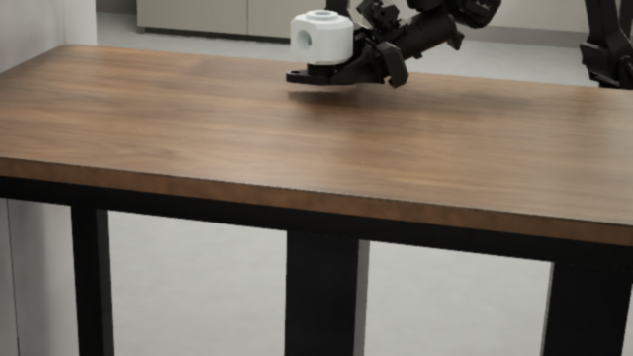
whats closer to the camera pixel [178, 140] or pixel [31, 336]
(A) pixel [178, 140] (B) pixel [31, 336]
Answer: A
farther from camera: pixel [122, 230] or pixel [347, 328]?
(A) pixel [347, 328] (B) pixel [122, 230]
Answer: B
So how far is pixel [556, 240] from pixel [363, 147]?
(A) 0.9 ft (B) 1.5 ft
Answer: A
